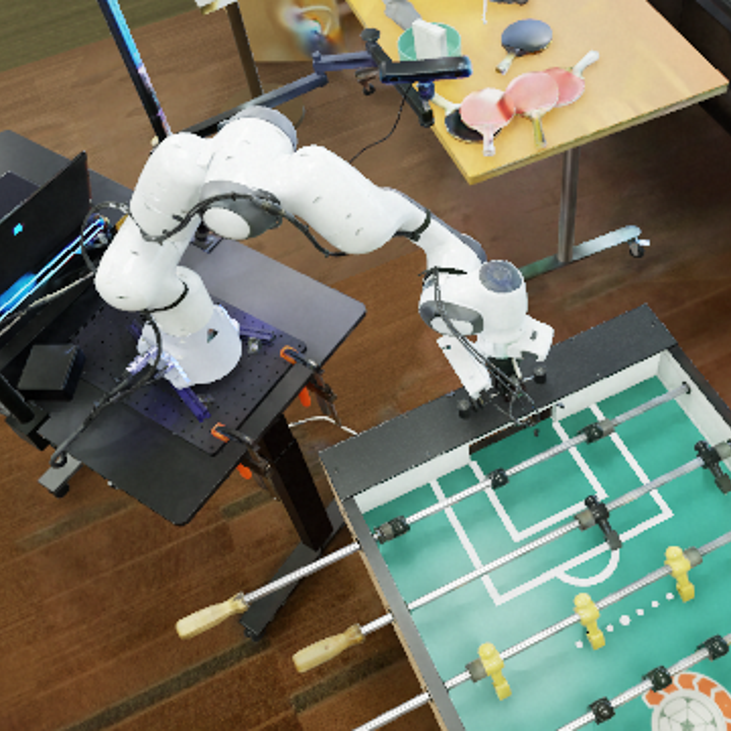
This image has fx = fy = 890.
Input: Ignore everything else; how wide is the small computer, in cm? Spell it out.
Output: Eleven centimetres
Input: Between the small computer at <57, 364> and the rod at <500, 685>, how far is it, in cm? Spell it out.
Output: One hundred eight centimetres
